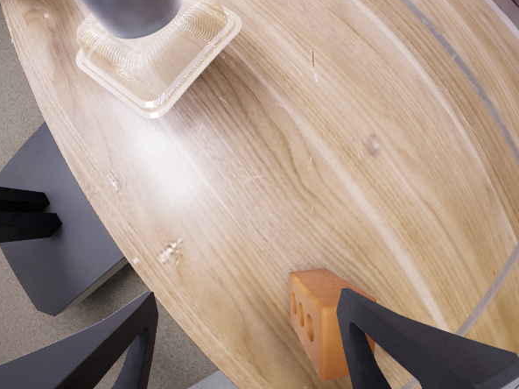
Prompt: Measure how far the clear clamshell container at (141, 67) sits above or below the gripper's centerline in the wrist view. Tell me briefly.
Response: About 98 millimetres up.

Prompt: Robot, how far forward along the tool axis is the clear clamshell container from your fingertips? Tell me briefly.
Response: The clear clamshell container: 122 millimetres.

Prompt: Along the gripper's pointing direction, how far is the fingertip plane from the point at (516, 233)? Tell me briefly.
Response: 136 millimetres from the fingertips.

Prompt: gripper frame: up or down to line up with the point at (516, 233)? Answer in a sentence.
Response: You'd move down.

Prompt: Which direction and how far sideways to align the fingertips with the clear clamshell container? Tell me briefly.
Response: Roughly 74 millimetres left for the clear clamshell container.

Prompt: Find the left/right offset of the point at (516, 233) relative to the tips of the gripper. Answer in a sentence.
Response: It's 394 millimetres right.

